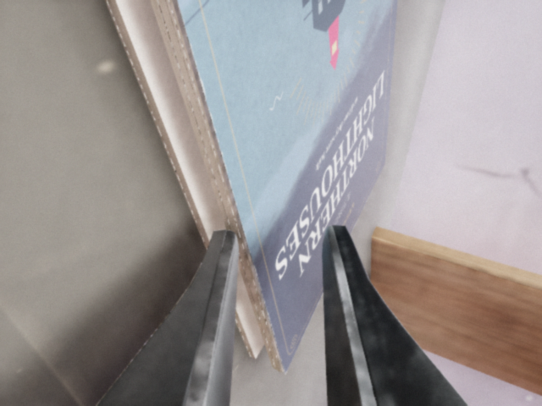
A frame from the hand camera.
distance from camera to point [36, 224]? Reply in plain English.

The depth is 8.9 centimeters.

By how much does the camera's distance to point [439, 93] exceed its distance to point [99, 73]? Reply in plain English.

I'd say 42.4 centimeters.

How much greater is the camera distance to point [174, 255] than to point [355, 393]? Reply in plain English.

Roughly 4.9 centimeters farther from the camera.

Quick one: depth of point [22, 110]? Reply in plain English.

It's 8.0 centimeters away.

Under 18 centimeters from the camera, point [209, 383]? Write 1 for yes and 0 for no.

1

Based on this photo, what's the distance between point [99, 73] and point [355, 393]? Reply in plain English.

approx 8.1 centimeters

